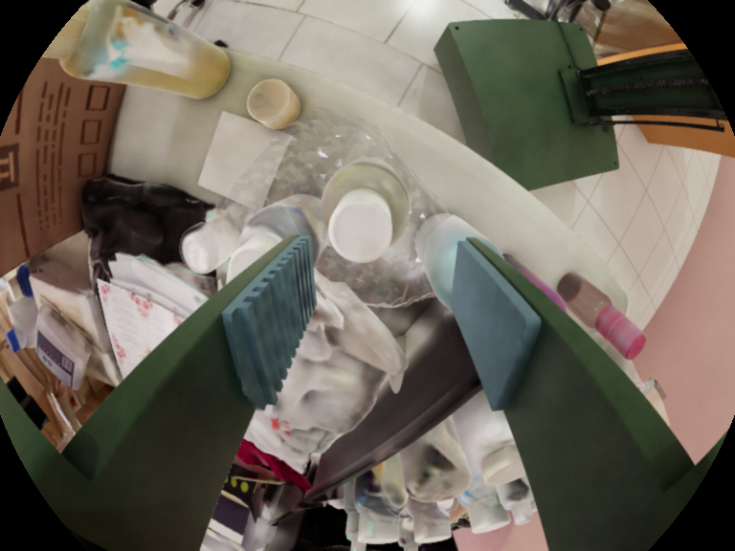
**Question:** I'd like the distance from the camera to the white bottle at 196,253.
**Answer:** The distance between the camera and the white bottle at 196,253 comes out to 0.211 m.

**Question:** I want the one farther from the camera, the point at 308,310 or the point at 208,234.
**Answer:** Measured from the camera, the farther of the point at 308,310 and the point at 208,234 is the point at 208,234.

**Question:** Relative to the point at 212,428, how far back does the point at 283,382 sit?
**Answer:** Measured from the camera, the point at 283,382 sits behind the point at 212,428 by 0.175 m.

**Question:** How far off is the point at 452,41 from whoever took this picture?
**Answer:** The depth of the point at 452,41 is 0.499 m.

**Question:** Depth check: which is nearer the camera, the point at 547,33 or the point at 388,501?
**Answer:** Between the point at 547,33 and the point at 388,501, the one closer to the camera is the point at 388,501.

**Question:** Work out how far the white bottle at 196,253 is from the point at 208,234.
**Answer:** Between the white bottle at 196,253 and the point at 208,234, the distance is 0.022 m.

